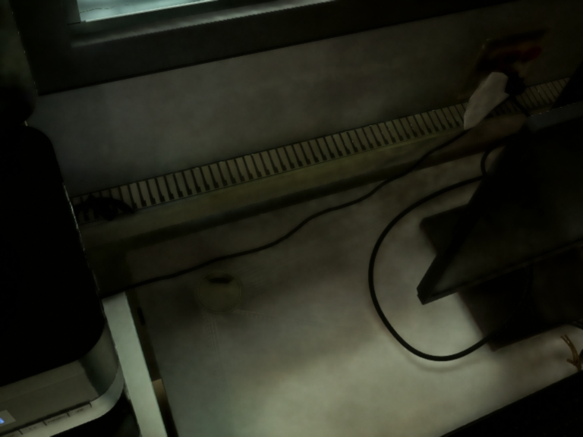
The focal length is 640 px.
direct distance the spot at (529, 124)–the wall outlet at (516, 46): 50.0 cm
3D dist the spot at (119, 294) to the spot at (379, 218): 46.2 cm
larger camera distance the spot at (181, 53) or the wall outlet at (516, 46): the wall outlet at (516, 46)
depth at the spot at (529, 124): 50.9 cm
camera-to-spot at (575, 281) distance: 102.7 cm
